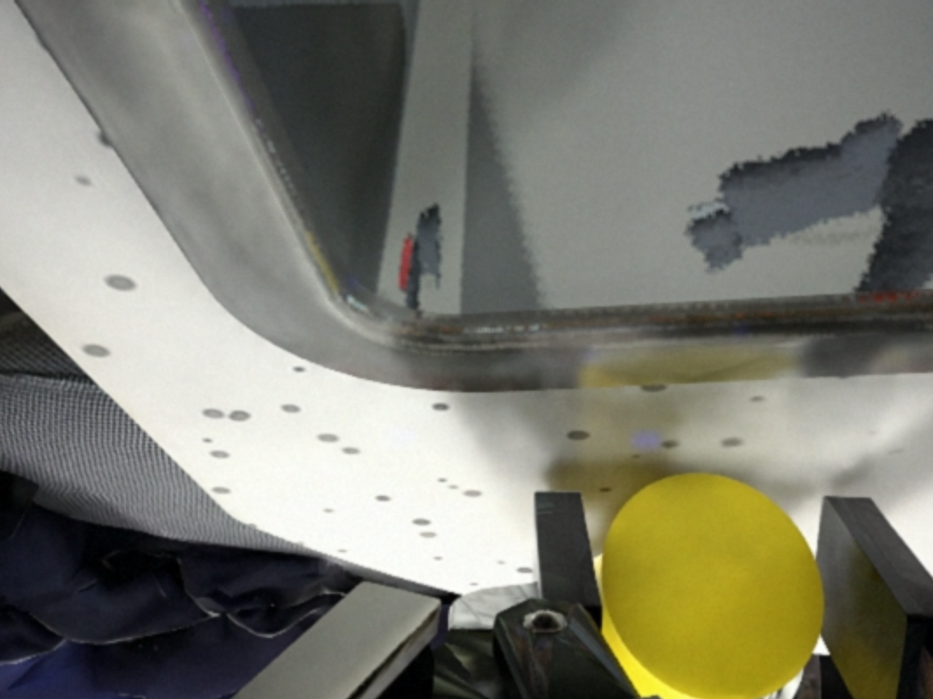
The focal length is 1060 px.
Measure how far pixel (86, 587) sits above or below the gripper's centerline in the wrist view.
Down by 168 mm

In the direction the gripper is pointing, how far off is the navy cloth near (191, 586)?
About 305 mm

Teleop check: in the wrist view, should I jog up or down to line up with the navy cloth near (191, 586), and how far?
Down by 174 mm

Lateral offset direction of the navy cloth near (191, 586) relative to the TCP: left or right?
Left

